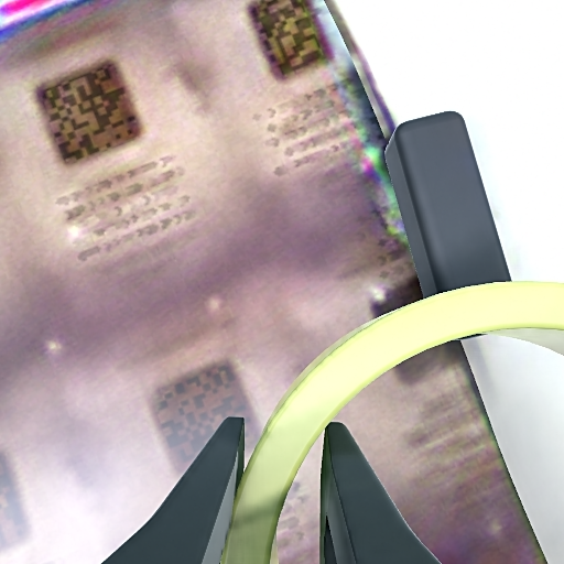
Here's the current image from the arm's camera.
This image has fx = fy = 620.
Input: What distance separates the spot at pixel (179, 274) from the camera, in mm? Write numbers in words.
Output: one hundred seventy-five millimetres
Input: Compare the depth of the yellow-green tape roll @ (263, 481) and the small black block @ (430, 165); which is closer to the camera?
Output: the yellow-green tape roll
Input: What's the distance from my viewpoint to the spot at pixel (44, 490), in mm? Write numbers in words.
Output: one hundred sixty-nine millimetres
